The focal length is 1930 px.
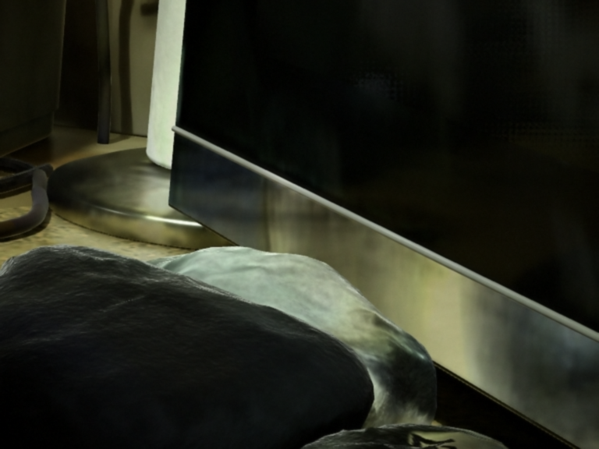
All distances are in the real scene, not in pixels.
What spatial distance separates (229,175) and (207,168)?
0.067 ft

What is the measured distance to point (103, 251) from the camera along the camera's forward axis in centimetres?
48.3

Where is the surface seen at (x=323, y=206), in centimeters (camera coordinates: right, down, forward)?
(0.7, -0.5, 58.5)

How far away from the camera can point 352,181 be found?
0.569 metres

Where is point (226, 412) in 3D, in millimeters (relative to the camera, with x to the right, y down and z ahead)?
(-15, 40, 406)

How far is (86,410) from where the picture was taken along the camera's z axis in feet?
1.288

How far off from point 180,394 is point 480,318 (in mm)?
120

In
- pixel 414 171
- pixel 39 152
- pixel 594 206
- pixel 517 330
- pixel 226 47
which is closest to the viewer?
pixel 594 206

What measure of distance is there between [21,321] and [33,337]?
1.1 cm

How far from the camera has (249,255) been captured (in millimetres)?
498

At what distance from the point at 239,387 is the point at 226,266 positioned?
0.083m

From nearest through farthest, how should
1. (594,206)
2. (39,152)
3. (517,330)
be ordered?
(594,206) → (517,330) → (39,152)

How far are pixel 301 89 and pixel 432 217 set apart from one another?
9.4 centimetres

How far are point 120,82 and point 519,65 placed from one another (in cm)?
50.9

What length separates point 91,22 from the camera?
0.969 meters

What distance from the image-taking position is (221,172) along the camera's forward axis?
2.157 ft

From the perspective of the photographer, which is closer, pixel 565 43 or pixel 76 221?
pixel 565 43

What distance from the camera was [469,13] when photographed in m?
0.507

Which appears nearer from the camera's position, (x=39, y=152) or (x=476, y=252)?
(x=476, y=252)

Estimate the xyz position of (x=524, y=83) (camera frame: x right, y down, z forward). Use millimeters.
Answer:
(56, -35, 482)

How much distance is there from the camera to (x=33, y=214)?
0.737 m

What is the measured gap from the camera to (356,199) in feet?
1.858

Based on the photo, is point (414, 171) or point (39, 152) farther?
point (39, 152)
